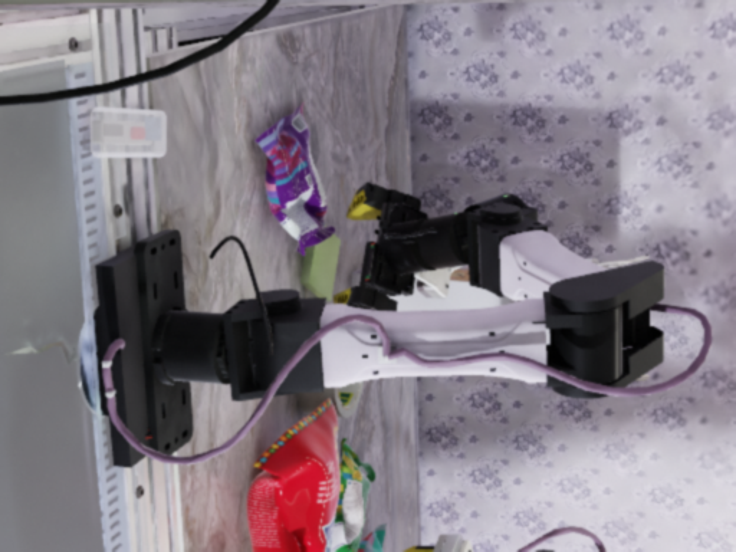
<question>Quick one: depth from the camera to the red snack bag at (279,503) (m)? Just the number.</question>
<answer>1.51</answer>
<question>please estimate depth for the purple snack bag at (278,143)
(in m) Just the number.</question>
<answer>1.52</answer>
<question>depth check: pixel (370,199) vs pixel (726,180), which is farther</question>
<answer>pixel (726,180)</answer>
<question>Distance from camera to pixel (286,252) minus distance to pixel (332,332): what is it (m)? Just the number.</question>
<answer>0.36</answer>
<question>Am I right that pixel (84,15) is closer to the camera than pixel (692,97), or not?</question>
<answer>yes</answer>
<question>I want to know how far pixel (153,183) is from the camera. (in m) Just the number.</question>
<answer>1.32</answer>
